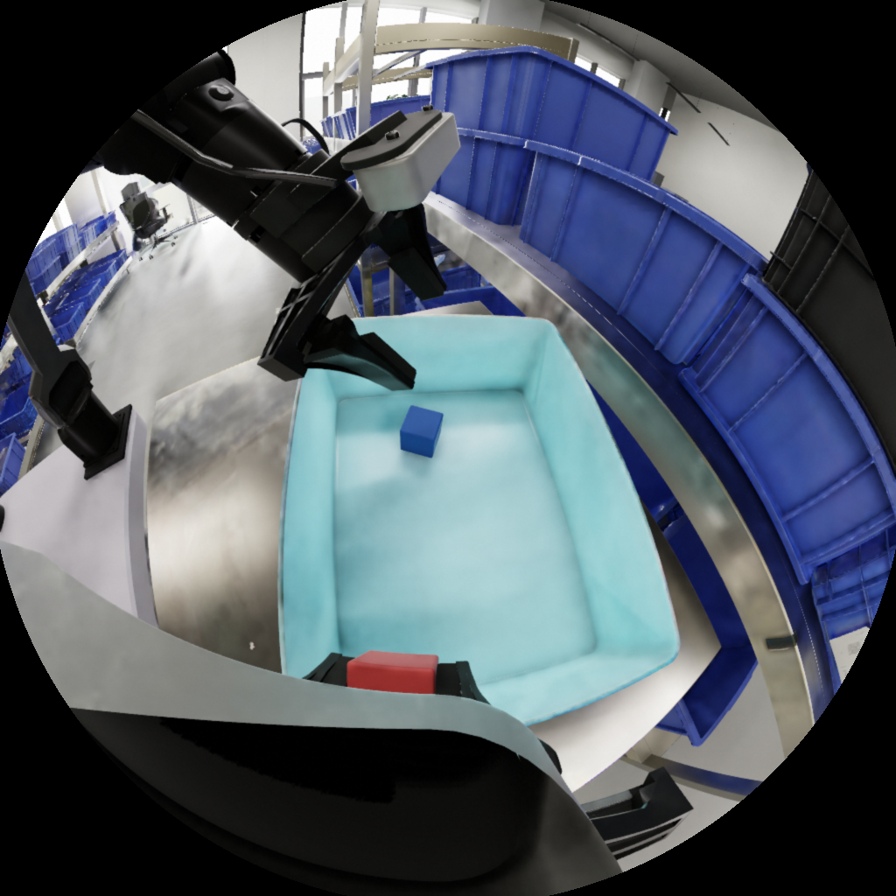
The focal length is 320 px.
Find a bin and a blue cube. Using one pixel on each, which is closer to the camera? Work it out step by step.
Bin: pixel (620, 214), depth ≈ 26.4 cm
Blue cube: pixel (424, 433), depth ≈ 29.0 cm
Depths: 26.4 < 29.0
Answer: bin
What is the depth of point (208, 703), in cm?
0.9
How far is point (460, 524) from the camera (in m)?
0.283
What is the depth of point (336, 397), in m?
0.337
